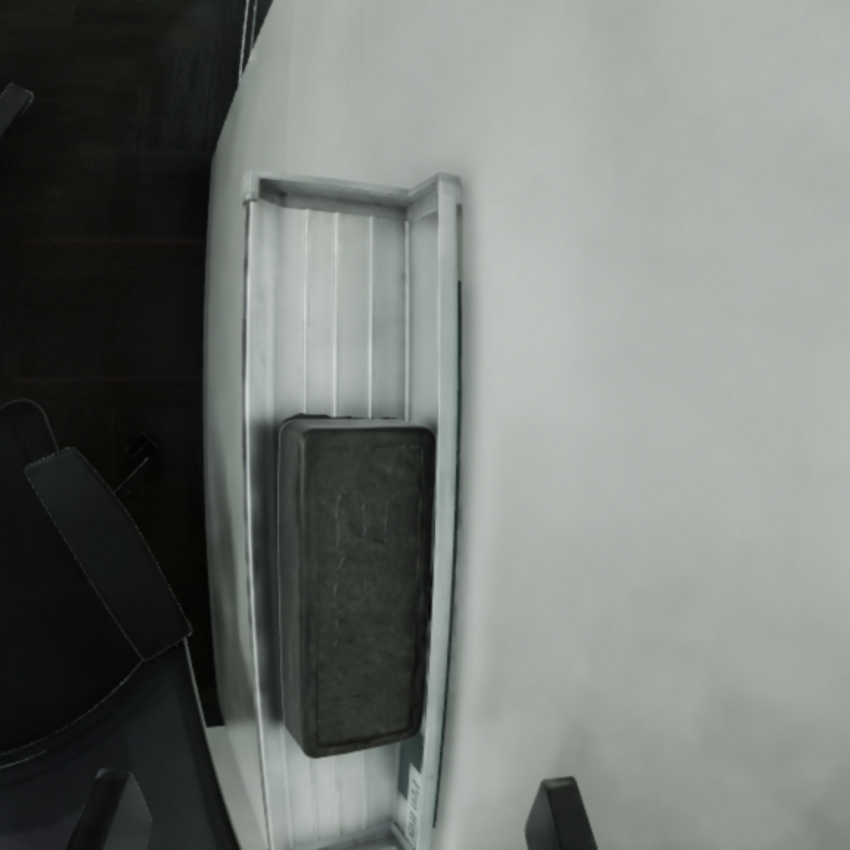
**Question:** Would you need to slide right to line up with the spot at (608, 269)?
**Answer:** yes

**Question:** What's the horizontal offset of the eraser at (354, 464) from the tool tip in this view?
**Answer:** right by 0.004 m

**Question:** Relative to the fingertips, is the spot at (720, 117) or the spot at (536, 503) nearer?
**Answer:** the spot at (536, 503)

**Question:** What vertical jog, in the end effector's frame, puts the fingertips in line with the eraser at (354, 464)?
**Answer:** up by 0.038 m

